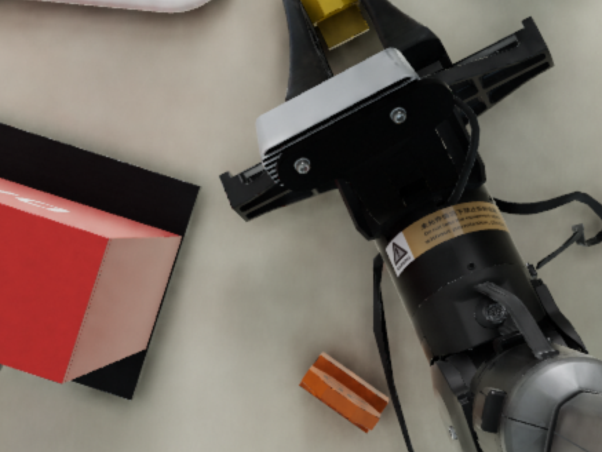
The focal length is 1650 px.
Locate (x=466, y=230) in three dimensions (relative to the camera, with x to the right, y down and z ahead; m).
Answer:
(0.072, 0.002, 0.714)

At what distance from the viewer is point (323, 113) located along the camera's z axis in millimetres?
682

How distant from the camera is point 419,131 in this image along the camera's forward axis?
68.9cm

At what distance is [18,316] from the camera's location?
0.63 m

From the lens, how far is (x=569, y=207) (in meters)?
0.81

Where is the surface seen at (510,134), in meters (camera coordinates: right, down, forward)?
(0.103, -0.045, 0.812)

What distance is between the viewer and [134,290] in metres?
0.73

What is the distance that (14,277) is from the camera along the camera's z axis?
24.97 inches

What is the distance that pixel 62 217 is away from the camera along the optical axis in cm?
66.9

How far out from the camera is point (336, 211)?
81.9 cm

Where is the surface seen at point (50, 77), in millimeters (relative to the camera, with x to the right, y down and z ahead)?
(-125, -74, 830)

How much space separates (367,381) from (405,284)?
0.353 ft

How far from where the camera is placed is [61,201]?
0.78 meters

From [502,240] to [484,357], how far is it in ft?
0.19
